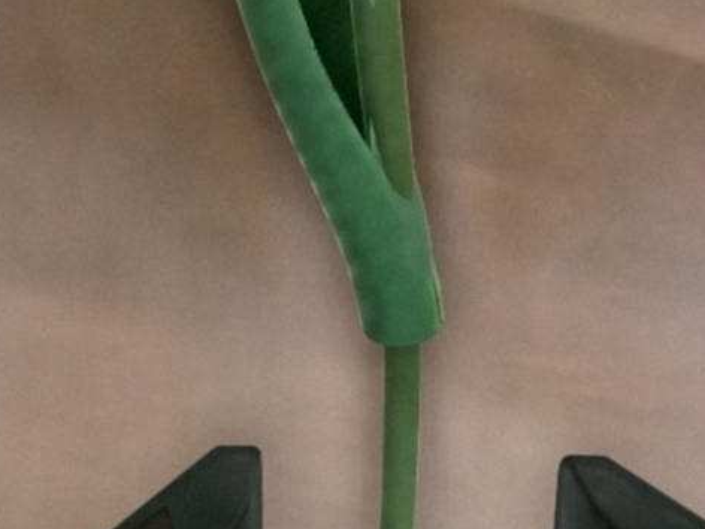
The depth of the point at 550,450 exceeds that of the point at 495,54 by 2.2 centimeters.
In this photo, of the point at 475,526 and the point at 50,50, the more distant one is the point at 475,526.
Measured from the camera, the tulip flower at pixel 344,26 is 10.5 centimeters away.
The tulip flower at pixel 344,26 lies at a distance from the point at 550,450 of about 5.9 centimeters.
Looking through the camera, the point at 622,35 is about 11.6 centimeters away.
